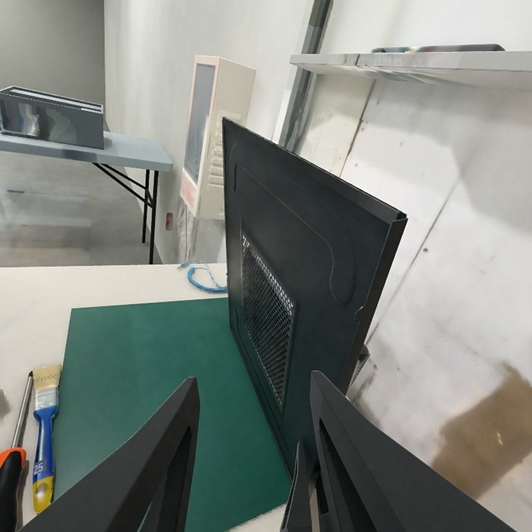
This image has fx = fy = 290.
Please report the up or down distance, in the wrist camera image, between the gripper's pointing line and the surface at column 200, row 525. Down by 12.0 inches
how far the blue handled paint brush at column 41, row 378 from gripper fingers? 17.4 inches
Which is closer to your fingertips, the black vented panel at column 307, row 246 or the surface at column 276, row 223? The black vented panel
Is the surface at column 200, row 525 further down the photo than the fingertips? Yes
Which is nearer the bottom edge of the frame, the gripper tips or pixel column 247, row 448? Pixel column 247, row 448
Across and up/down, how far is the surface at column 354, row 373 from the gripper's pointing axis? Right by 5.6 inches, down by 9.2 inches
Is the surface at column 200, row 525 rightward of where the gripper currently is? No
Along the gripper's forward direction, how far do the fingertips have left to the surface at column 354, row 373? 9.6 inches
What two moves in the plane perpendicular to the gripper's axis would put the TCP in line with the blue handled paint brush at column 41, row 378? Left by 11.5 inches, down by 8.8 inches
